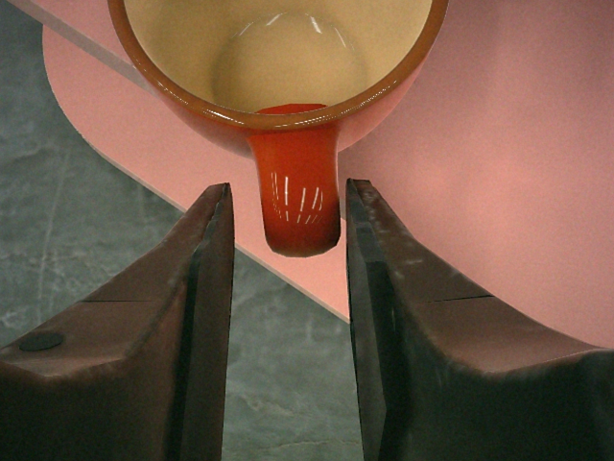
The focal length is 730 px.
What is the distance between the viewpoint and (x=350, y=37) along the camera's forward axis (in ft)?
0.613

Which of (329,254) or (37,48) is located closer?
(329,254)

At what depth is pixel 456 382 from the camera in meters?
0.063

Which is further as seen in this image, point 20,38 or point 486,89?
point 20,38

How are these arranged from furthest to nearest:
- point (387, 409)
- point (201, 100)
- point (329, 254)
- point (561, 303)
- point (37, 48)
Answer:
point (37, 48) → point (329, 254) → point (561, 303) → point (201, 100) → point (387, 409)

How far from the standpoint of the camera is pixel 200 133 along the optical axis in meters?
0.150

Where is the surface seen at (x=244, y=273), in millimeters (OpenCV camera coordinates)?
(-33, 22, 381)

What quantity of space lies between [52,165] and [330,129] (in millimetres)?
301

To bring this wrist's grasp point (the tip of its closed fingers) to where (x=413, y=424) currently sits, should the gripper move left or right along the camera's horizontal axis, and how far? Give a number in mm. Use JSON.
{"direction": "right", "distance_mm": 17}

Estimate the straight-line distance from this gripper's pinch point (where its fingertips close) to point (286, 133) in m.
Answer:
0.014

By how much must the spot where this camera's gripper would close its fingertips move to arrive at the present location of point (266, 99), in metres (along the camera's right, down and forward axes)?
(-0.006, -0.023, 0.041)

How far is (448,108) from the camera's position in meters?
0.192

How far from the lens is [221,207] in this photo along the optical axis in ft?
0.431

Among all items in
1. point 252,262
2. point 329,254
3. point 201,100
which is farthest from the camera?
point 252,262

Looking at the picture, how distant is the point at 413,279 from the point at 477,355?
30mm

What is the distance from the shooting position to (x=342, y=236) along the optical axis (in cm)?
35.5

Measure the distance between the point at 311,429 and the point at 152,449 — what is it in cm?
29.1

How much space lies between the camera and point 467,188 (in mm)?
186

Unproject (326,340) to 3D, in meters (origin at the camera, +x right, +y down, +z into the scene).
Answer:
(0.010, 0.056, 0.371)

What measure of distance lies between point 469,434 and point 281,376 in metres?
0.314

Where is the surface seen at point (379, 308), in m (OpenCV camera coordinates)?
(0.010, 0.011, 0.098)

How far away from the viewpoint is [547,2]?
19.9 centimetres

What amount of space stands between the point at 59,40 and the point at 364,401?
1.065ft

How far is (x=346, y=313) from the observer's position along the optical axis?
1.133 ft

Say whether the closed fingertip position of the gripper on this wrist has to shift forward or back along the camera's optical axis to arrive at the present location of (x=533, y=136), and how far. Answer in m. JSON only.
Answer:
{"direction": "forward", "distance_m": 0.045}

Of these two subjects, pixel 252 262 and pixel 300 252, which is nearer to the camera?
pixel 300 252

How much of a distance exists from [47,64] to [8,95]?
44 millimetres
